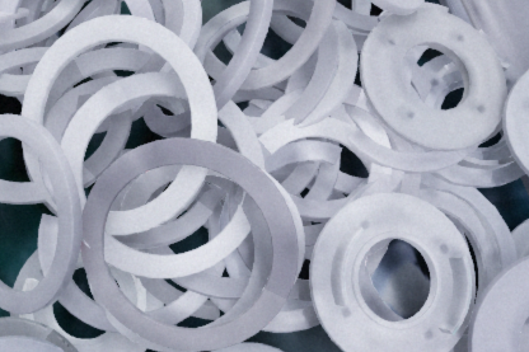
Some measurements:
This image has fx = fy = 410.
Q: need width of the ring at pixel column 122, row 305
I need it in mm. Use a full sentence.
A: Measured across, the ring at pixel column 122, row 305 comes to 50mm.
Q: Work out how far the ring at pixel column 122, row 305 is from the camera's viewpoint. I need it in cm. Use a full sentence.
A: Seen from the camera, the ring at pixel column 122, row 305 lies at a depth of 9.9cm.
